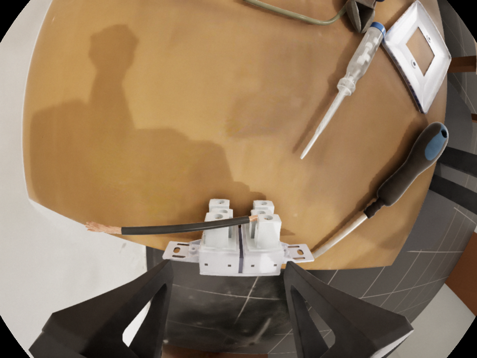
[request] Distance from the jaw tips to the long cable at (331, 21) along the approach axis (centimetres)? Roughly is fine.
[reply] Roughly 3 cm.
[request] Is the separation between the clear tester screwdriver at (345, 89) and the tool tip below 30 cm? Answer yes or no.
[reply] Yes
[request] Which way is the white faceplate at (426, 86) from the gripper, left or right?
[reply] Right, I think.
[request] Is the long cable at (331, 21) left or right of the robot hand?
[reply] Right!
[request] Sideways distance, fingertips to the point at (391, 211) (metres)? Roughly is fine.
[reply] It's 0.15 m to the right.
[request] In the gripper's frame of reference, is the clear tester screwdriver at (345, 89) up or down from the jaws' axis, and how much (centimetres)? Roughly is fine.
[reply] Shift 11 cm up.
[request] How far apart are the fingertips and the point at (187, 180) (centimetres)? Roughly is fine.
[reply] It measures 6 cm.
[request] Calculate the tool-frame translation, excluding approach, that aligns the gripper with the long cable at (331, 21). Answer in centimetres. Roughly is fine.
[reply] Move 7 cm to the right and 16 cm up.
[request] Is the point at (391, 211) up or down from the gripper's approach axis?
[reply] In the gripper's own frame, pointing straight at the point at (391, 211) requires the gripper to move up.
